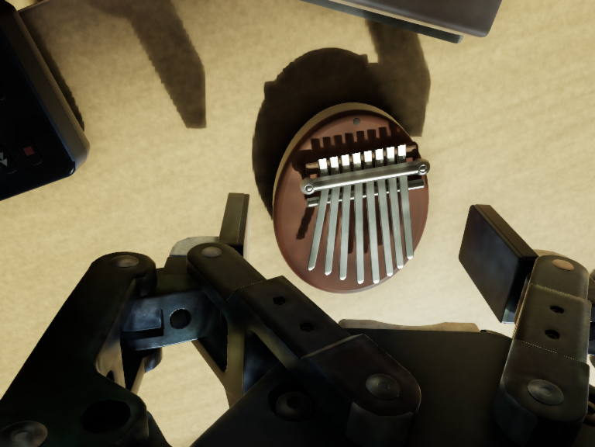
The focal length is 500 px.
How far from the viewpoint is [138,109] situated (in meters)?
0.173

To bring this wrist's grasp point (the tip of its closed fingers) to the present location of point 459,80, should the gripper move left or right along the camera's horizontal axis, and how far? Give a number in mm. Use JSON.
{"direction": "right", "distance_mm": 37}

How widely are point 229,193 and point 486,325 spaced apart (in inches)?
5.36

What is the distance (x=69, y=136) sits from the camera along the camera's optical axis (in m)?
0.155

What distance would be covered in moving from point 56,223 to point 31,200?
12mm

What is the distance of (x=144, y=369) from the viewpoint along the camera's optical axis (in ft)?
0.383

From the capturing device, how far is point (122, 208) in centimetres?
18.9

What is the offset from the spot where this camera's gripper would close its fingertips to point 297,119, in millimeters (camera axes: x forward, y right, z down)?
(4, -19, -34)

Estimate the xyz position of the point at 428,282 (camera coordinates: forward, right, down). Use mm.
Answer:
(211, 56, 25)

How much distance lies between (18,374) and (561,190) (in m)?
0.191

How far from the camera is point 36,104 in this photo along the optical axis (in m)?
0.145

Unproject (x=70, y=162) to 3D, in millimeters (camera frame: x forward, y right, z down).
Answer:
(153, -70, -19)

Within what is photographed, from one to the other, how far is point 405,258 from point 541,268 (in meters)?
0.068

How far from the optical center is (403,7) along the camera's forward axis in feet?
0.408

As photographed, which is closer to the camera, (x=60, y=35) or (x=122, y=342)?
(x=122, y=342)

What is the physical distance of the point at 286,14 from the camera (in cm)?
16.2

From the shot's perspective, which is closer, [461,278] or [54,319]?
[54,319]

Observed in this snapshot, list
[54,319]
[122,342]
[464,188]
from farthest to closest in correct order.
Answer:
1. [464,188]
2. [122,342]
3. [54,319]

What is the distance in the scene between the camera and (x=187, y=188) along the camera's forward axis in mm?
186

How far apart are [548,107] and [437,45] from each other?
0.159ft

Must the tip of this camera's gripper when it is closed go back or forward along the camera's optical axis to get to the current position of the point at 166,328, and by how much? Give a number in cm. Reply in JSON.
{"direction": "back", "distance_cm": 5.9}

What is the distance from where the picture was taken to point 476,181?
0.628 ft

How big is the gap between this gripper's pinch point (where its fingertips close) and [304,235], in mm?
20

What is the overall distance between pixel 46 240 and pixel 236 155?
8.2 cm

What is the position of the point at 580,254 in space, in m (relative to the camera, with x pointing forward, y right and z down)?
(0.208, 0.119, 0.013)

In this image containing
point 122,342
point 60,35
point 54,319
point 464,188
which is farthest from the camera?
point 464,188

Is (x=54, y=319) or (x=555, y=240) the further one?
(x=555, y=240)
